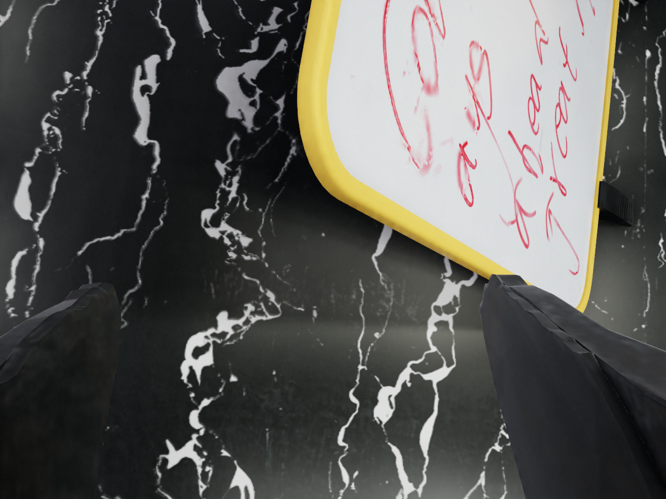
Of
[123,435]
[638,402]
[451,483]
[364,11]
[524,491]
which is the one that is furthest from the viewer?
[451,483]

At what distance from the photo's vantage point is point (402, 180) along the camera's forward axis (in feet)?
0.712

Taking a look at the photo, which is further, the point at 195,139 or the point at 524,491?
the point at 195,139

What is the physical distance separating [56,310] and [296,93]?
0.306 m

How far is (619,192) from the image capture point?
414 mm

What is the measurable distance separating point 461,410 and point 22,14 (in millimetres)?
326

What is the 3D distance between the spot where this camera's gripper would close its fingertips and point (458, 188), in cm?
12.5

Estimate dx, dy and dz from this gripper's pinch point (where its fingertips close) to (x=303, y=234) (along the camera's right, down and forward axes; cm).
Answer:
(-1.0, -1.3, 26.1)

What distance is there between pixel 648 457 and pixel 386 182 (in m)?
0.133

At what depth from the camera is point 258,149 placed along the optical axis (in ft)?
1.321

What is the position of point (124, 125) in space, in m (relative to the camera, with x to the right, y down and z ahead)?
(-0.114, -0.068, 0.393)

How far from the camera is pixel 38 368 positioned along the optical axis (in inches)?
4.06

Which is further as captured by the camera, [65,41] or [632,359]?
[65,41]

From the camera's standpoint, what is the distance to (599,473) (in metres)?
0.096

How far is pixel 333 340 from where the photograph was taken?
1.292 feet

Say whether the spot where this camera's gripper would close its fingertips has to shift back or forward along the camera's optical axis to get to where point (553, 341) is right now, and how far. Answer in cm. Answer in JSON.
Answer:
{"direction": "back", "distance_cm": 3.1}

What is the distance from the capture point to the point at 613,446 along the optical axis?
0.296 feet

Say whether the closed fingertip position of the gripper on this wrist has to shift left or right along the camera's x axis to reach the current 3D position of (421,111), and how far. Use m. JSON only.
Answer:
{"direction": "right", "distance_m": 0.035}

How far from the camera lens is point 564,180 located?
35.4 centimetres

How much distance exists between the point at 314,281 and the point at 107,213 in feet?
0.384

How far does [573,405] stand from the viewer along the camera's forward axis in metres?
0.103

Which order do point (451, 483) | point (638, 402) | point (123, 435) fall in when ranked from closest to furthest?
point (638, 402), point (123, 435), point (451, 483)

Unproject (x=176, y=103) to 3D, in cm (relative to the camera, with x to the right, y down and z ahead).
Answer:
(-8.7, -8.1, 39.9)

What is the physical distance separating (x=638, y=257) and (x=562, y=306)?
34.4 centimetres

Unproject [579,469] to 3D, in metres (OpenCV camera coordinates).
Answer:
(0.036, 0.032, 0.103)

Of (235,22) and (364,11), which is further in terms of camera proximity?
(235,22)

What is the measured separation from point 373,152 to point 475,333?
0.230 meters
